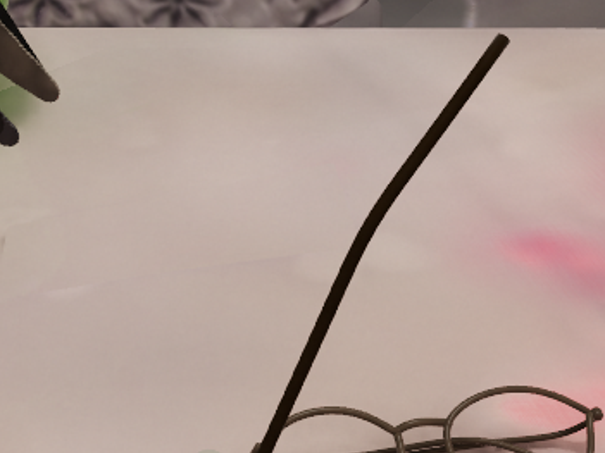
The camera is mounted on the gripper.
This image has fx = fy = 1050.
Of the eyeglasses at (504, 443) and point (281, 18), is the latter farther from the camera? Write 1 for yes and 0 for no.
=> 1
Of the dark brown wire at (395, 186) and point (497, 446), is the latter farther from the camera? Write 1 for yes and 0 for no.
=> 1
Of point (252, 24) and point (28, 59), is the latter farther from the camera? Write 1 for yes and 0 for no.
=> 0
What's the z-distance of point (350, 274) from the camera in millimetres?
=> Roughly 232 millimetres.
